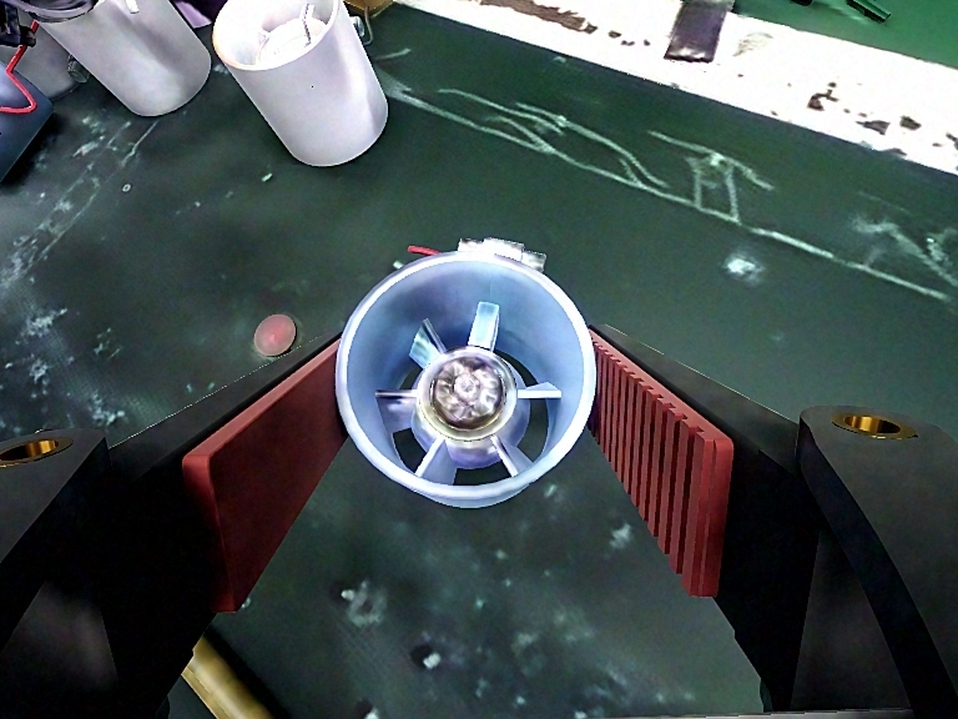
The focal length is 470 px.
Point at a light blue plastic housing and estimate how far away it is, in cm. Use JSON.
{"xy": [438, 303], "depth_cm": 12.9}
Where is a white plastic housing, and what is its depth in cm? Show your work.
Position in the image: (302, 68)
Opposite edges: (238, 83), (378, 83)
Span in pixels = 378 - 238 = 140 px
Physical span ~ 6.1 cm
Distance = focal length * physical span / span in pixels = 470 * 6.1 / 140 = 20.5 cm
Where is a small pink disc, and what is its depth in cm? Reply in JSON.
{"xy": [282, 332], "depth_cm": 20.9}
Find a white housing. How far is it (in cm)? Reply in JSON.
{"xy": [127, 51], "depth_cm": 23.5}
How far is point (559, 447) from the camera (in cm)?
9.7
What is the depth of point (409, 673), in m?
0.162
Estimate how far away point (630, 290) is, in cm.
19.1
